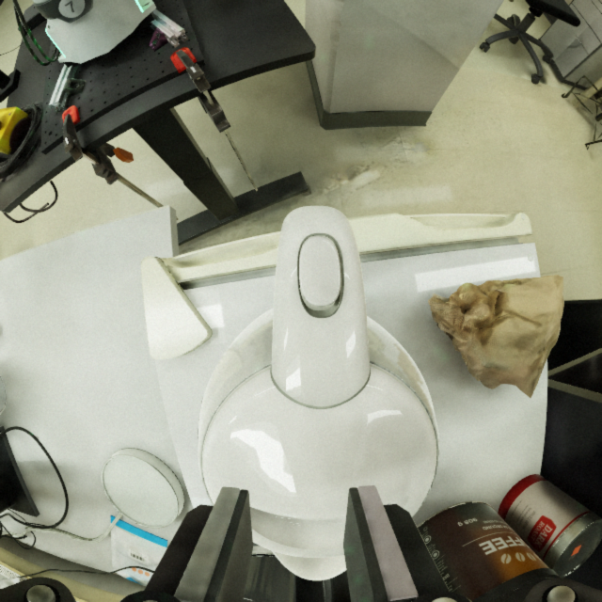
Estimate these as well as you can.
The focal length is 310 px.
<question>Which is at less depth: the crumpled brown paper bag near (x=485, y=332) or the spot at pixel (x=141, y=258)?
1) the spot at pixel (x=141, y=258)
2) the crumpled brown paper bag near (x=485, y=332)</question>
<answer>2</answer>
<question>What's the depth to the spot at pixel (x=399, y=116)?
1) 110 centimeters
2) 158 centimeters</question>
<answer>1</answer>
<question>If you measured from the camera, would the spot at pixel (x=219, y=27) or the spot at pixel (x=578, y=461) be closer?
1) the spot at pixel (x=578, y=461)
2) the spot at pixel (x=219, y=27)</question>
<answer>1</answer>
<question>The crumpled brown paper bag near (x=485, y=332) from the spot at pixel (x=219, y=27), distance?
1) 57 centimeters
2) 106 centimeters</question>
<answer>1</answer>
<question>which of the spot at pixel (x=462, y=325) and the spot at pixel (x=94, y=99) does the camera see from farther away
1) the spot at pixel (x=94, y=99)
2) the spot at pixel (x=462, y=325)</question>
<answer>1</answer>
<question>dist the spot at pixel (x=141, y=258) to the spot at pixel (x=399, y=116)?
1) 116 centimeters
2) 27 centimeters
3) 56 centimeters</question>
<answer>1</answer>
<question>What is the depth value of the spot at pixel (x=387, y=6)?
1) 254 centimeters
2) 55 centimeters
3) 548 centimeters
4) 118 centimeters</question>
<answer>2</answer>
